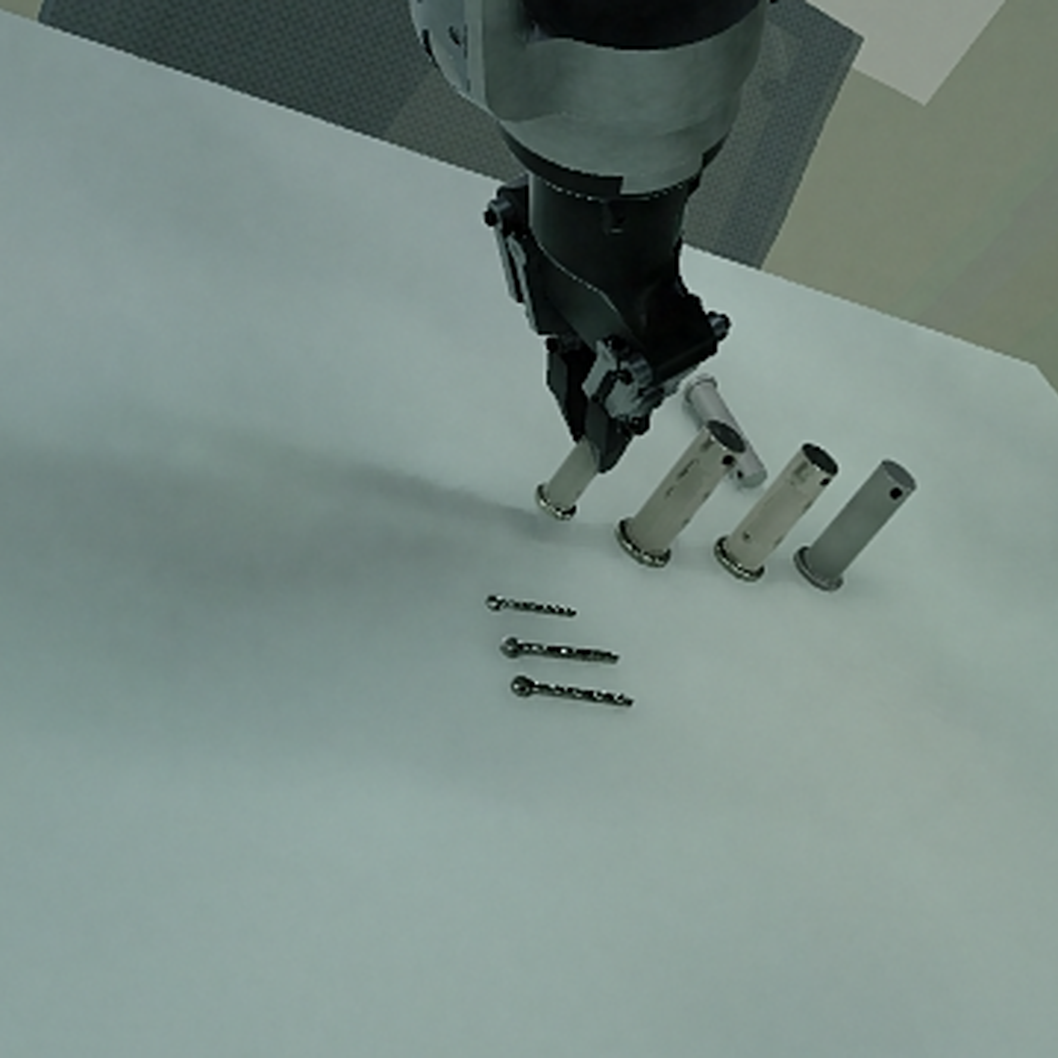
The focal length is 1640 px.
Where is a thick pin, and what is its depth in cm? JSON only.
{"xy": [850, 530], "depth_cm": 74.5}
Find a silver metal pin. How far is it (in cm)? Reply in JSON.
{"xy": [583, 471], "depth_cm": 63.4}
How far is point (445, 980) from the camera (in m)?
0.460
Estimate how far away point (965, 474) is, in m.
0.969
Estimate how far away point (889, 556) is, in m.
0.827
